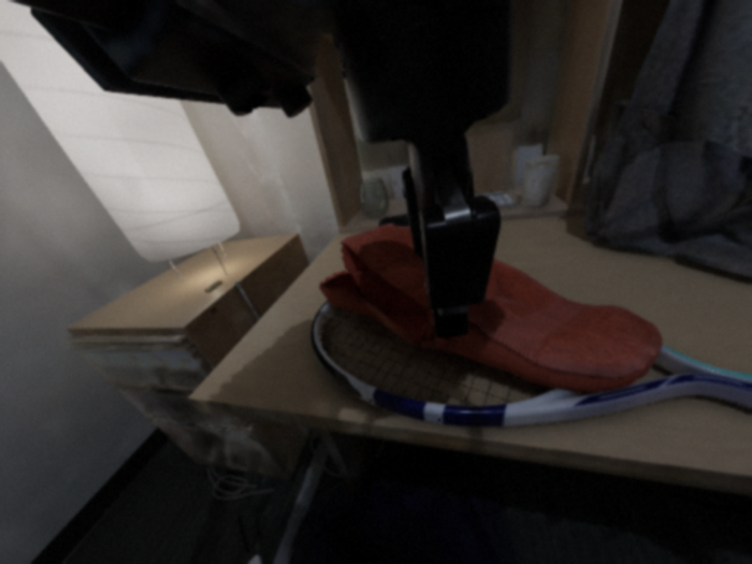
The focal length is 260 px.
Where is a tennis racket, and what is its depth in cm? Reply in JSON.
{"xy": [564, 406], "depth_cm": 21.7}
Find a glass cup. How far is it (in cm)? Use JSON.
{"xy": [379, 201], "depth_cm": 74.7}
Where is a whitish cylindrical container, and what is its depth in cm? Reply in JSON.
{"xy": [535, 188], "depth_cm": 62.0}
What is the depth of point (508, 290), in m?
0.329
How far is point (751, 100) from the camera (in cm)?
28.7
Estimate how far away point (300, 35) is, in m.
0.120
